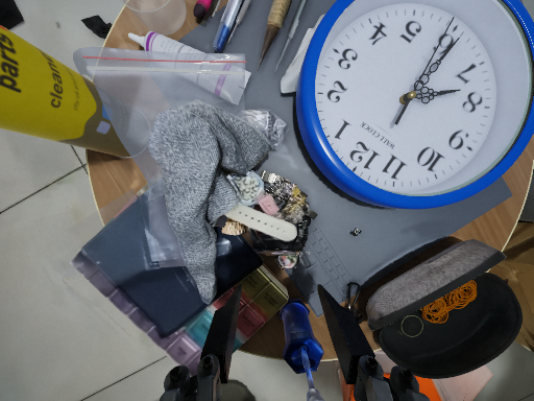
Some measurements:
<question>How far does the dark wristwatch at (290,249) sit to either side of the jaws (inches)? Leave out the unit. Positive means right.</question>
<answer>0.6</answer>
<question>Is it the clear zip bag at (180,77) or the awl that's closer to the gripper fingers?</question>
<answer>clear zip bag</answer>
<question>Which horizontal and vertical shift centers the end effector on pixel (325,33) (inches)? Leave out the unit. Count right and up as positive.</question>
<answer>(1.8, 8.5)</answer>
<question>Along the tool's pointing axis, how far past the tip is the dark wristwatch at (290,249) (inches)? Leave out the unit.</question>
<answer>1.7</answer>
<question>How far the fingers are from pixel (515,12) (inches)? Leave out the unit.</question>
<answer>13.4</answer>
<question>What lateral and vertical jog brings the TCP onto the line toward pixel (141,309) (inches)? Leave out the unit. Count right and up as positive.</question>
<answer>(-6.2, -2.8)</answer>
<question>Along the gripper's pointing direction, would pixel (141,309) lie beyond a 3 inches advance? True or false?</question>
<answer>false</answer>
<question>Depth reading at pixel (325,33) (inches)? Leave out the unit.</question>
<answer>7.0</answer>
